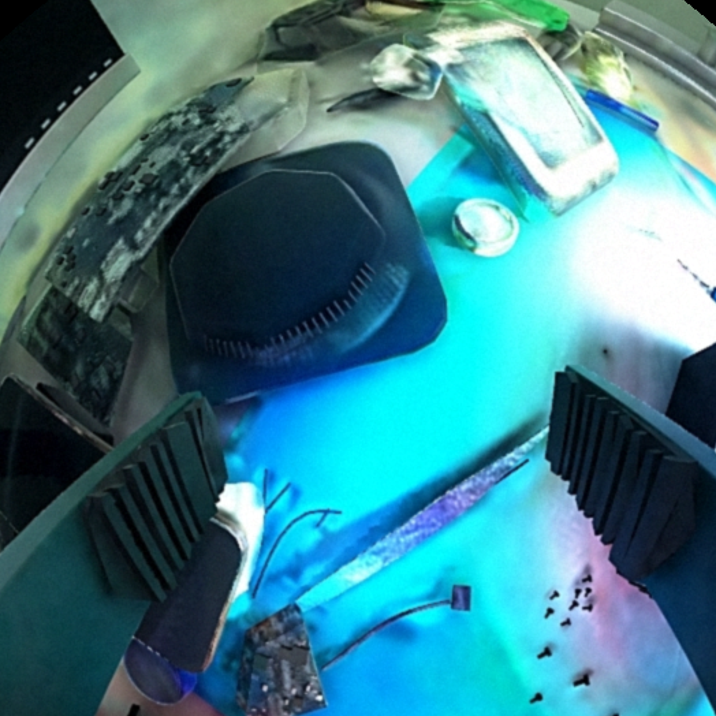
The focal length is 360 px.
Prompt: Which lies at the greater depth: the white tray seen at (563,131) or the dark rounded square block seen at (239,268)?
[A] the dark rounded square block
[B] the white tray
Response: B

Prompt: Depth of the long thin strip seen at (450,504) from the viewer?
[A] 4.2 cm
[B] 7.1 cm
[C] 12.1 cm
Response: C

Prompt: The circuit board seen at (159,160) is how far from the camera?
[A] 19.1 cm
[B] 10.9 cm
Response: A

Prompt: Report the depth value at the surface at (265,491).
[A] 22.6 cm
[B] 8.3 cm
[C] 5.0 cm
[D] 13.7 cm
Response: D

Prompt: From this vantage point, how far off is the surface at (172,461)?
[A] 11.6 cm
[B] 6.0 cm
Response: B

Prompt: The surface at (219,104) is less than 30 cm from camera, true?
[A] Yes
[B] No
Response: A

Prompt: Give the depth of the surface at (159,690) relative to the camera.
[A] 4.4 cm
[B] 9.6 cm
[C] 20.9 cm
[D] 45.5 cm
Response: B

